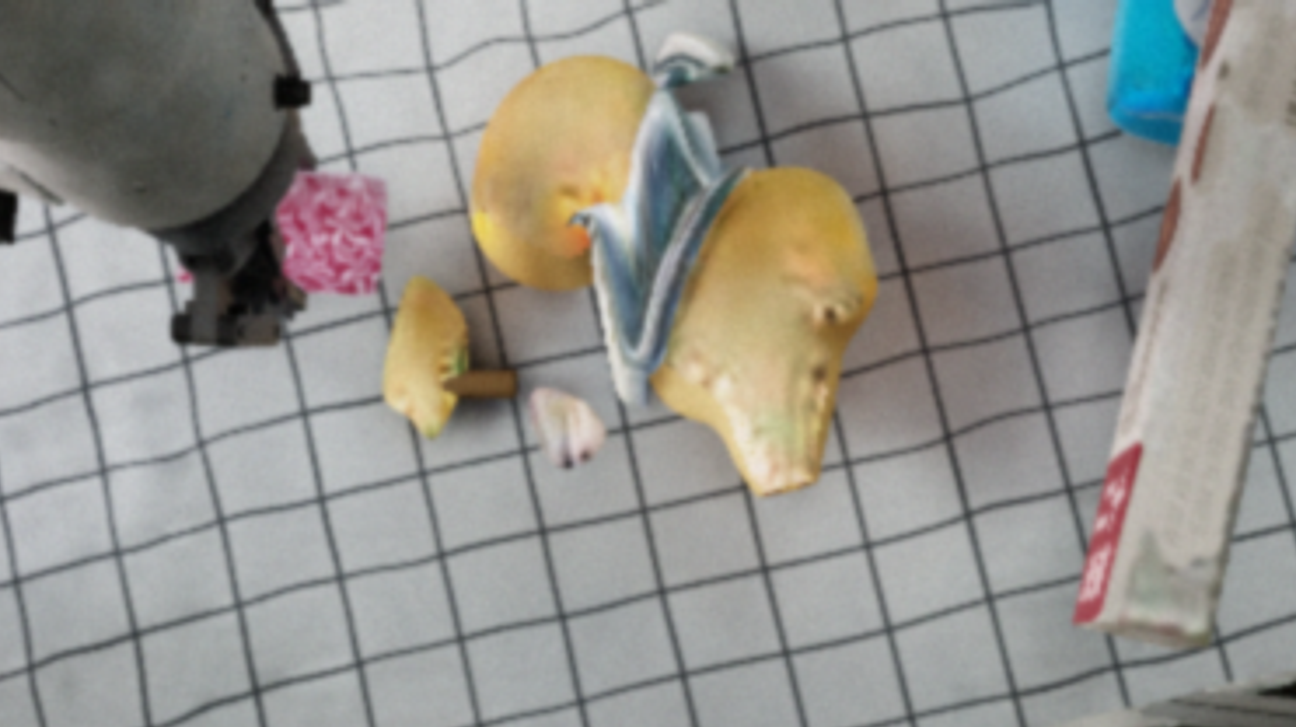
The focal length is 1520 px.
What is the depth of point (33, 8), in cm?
34.4
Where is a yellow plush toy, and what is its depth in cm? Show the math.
Pixel: (763, 267)
Edge pixels: (531, 73), (834, 393)
Apparent size = sqrt((834 - 531)**2 + (393 - 73)**2) = 441 px
Actual size ~ 18.5 cm
Depth = focal length * actual size / apparent size = 1520 * 18.5 / 441 = 63.8 cm
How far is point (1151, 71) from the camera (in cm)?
65.1
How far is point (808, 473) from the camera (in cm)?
62.3
